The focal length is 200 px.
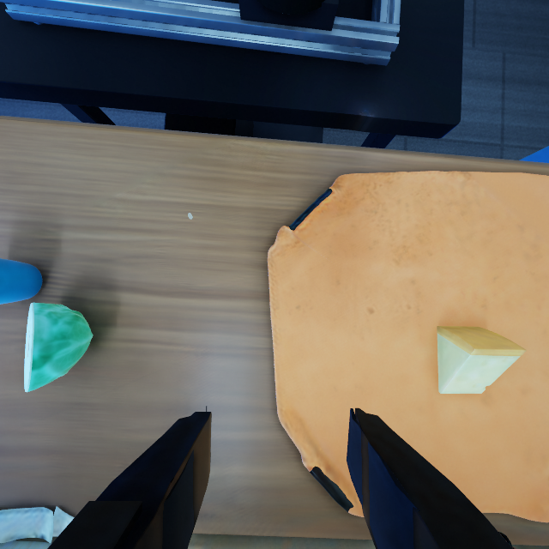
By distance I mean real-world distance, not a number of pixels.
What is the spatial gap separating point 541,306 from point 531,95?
5.489 ft

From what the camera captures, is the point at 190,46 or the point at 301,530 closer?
the point at 301,530

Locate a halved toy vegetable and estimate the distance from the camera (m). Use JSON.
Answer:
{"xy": [48, 348], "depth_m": 0.123}

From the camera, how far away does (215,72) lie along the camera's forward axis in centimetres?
20.5

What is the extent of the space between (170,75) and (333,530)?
17.73 inches

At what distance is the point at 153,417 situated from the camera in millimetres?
166

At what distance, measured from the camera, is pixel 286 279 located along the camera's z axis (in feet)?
0.562

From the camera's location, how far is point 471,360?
14.7cm

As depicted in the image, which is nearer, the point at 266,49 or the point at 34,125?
the point at 34,125

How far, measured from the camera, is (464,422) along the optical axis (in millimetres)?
171

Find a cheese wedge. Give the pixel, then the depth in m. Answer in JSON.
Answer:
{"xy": [474, 347], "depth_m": 0.142}

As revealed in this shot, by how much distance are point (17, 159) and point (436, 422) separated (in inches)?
16.81

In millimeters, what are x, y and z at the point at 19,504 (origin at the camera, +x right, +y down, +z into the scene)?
(-207, 186, 160)

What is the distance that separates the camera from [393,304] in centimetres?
17.4

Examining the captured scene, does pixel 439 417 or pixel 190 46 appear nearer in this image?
pixel 439 417

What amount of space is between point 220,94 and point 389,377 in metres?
0.317

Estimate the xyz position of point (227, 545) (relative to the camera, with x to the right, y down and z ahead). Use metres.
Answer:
(-0.038, 0.222, 0.162)

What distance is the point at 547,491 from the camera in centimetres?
16.8

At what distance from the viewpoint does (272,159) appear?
0.178 meters
